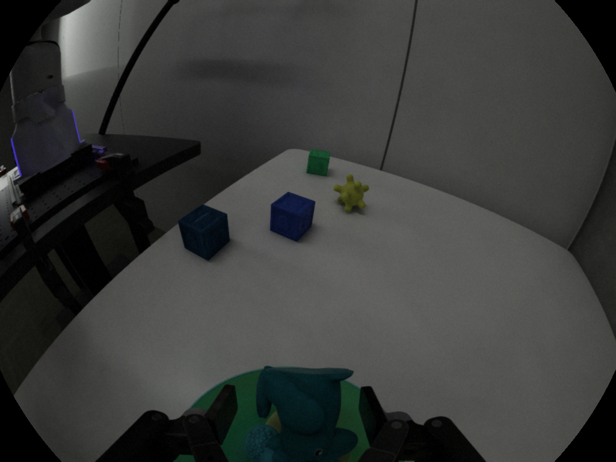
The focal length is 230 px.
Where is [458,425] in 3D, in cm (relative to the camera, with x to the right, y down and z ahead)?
(16.9, 21.9, 15.7)

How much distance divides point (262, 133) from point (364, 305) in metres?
0.70

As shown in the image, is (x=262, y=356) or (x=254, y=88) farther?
(x=254, y=88)

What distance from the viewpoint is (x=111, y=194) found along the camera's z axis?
26.8 cm

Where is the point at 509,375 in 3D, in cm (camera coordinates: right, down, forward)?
(28.9, 20.7, 19.6)

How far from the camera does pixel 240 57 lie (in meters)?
0.63

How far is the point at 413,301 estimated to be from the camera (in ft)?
1.00

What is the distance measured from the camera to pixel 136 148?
0.41 metres

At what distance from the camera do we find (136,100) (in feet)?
2.90

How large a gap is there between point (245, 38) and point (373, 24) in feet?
1.40

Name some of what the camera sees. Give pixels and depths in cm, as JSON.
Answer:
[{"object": "dark teal cube", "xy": [207, 221], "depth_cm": 30.9}, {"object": "blue cube", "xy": [296, 218], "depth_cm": 35.4}, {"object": "green cube", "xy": [322, 161], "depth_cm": 57.6}, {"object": "yellow spiky toy", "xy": [351, 197], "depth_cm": 45.1}]

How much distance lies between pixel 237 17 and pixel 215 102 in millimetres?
348

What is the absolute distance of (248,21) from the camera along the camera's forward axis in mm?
545

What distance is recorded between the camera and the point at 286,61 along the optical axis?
0.60 m

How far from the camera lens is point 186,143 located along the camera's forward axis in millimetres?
433

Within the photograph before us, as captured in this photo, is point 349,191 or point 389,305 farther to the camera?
point 349,191

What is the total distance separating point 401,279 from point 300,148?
582 millimetres

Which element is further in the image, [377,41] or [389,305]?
[377,41]
